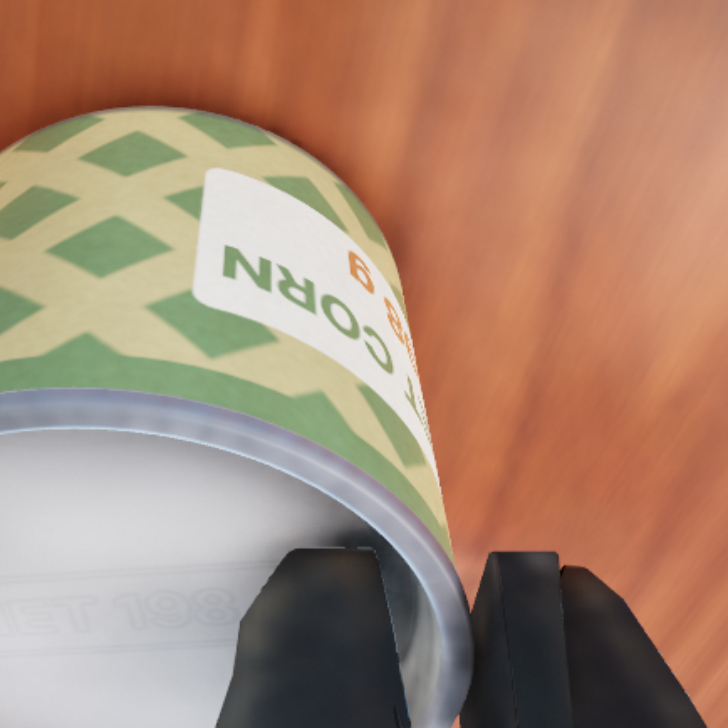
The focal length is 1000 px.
camera range to the spot at x=658, y=143	12.2 centimetres
estimated depth of the spot at x=104, y=517	8.8 centimetres
est. distance the spot at x=591, y=240 to the spot at x=14, y=225	7.2 centimetres
the spot at x=14, y=225 or the spot at x=591, y=240 nearer camera	the spot at x=14, y=225
camera depth of the spot at x=83, y=269	8.6 centimetres
real distance the spot at x=168, y=596 to the spot at x=658, y=143	7.7 centimetres
the spot at x=616, y=507 depth estimate	16.1 centimetres
